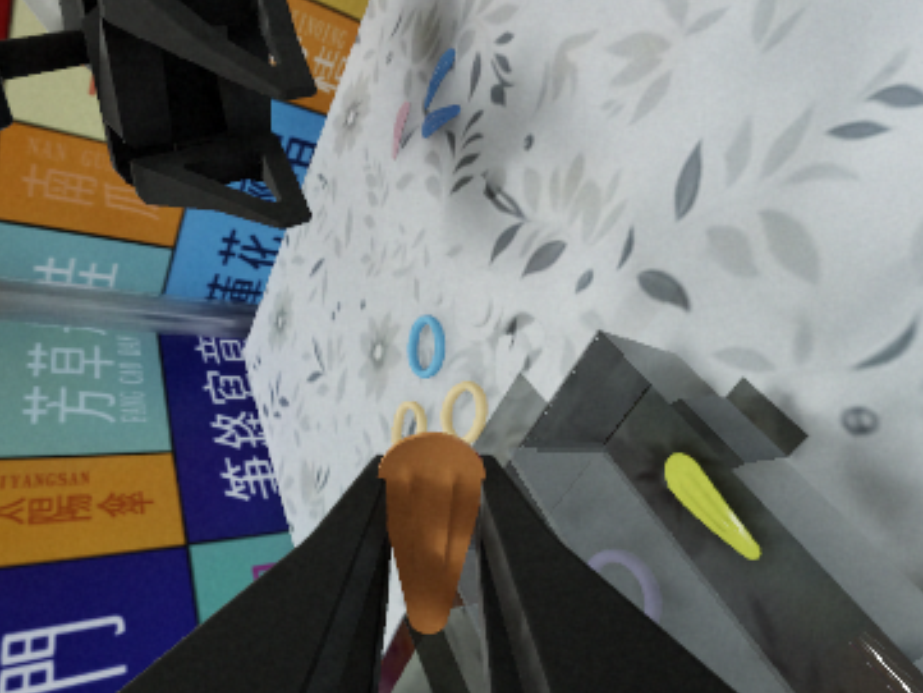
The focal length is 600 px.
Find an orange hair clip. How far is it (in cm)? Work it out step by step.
Position in the image: (435, 543)
Edge pixels: (388, 538), (475, 525)
Span in pixels = √((475 - 388)² + (538 - 525)²) = 88 px
Physical span ≈ 1.5 cm
Distance = focal length · physical span / span in pixels = 600 · 1.5 / 88 = 10.2 cm
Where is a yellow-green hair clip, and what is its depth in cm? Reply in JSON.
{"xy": [691, 492], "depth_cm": 22.9}
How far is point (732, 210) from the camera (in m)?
0.24
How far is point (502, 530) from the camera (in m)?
0.08
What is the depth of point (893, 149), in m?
0.20
